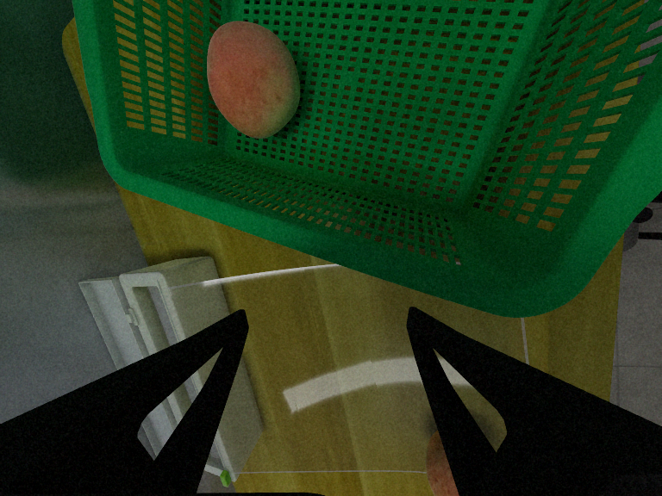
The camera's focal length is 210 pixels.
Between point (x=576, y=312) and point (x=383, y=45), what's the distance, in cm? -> 29.8 centimetres
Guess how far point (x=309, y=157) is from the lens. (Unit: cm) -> 22.4 centimetres
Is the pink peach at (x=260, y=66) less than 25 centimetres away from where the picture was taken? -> yes
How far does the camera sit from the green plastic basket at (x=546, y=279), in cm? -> 10.4 centimetres
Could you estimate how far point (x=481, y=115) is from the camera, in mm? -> 176 millimetres
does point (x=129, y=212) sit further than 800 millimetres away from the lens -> no
